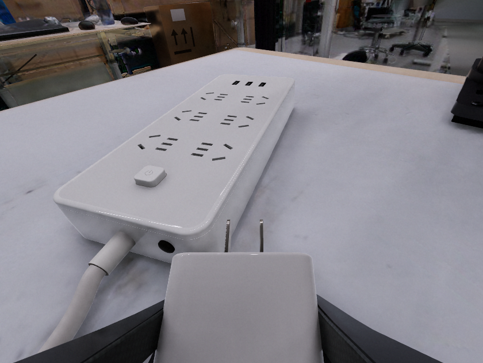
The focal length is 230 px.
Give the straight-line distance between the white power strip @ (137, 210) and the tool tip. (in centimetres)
6.4 cm.
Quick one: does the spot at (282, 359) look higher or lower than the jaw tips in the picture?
Lower.
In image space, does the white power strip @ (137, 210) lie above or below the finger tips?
Above.
